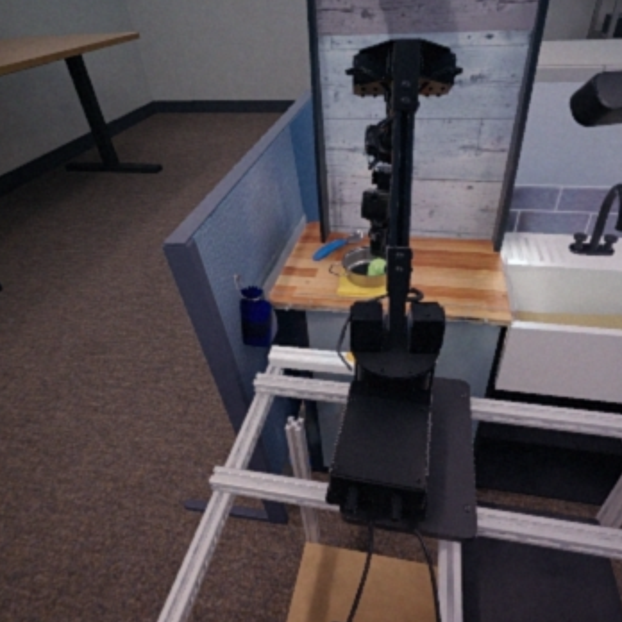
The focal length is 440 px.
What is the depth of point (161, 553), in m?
0.939
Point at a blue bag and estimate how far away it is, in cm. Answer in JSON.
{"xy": [252, 324], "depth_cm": 71.3}
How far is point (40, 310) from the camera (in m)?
1.656
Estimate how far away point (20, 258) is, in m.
1.975
